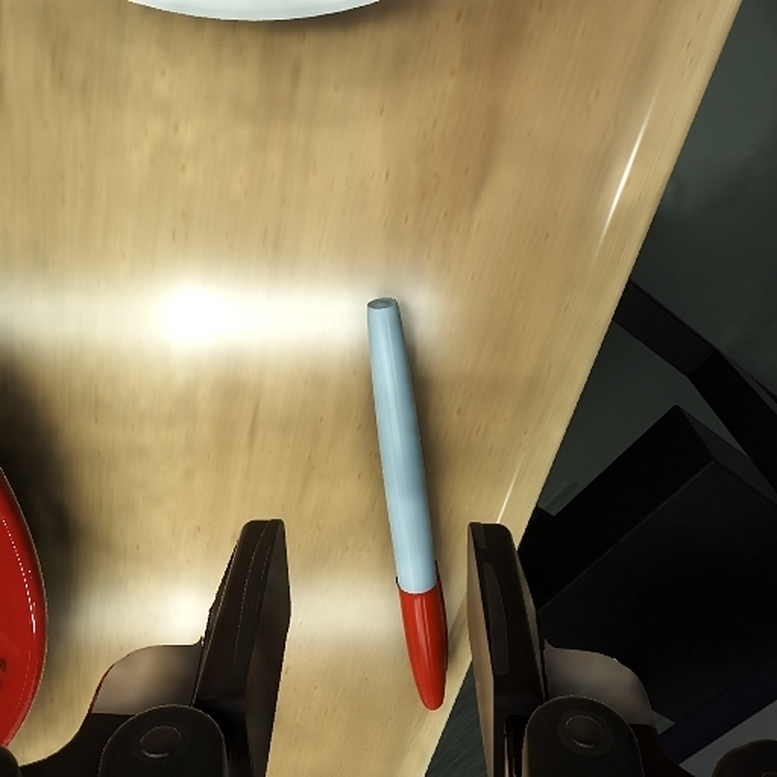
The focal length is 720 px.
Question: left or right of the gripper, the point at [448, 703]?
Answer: right

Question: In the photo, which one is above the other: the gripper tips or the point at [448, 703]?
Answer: the gripper tips

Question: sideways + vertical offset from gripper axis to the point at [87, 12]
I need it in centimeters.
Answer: 5.8 cm left, 8.8 cm up

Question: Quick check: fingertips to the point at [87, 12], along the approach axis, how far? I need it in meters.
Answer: 0.061 m

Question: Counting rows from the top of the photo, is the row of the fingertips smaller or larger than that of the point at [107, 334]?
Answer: larger

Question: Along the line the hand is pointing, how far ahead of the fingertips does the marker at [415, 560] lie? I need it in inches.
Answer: 2.4 in

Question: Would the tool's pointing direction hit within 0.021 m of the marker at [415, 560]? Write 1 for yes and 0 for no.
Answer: 0

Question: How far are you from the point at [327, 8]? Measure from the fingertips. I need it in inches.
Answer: 3.8 in

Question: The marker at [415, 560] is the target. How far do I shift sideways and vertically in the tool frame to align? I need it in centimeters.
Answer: 0.9 cm right, 4.5 cm down

